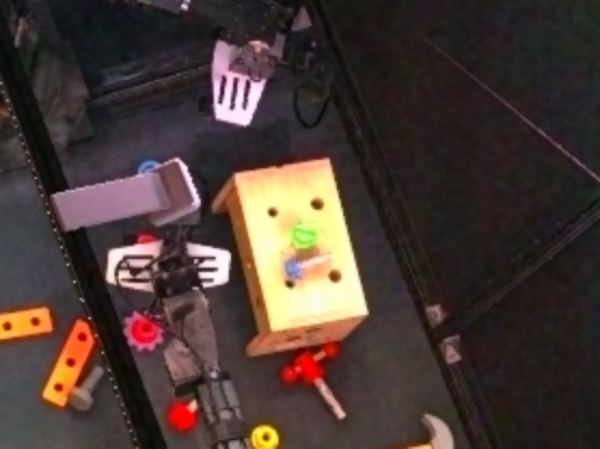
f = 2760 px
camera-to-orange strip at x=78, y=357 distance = 11.2 feet.
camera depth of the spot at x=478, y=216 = 11.0 feet.
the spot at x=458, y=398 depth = 11.5 feet.
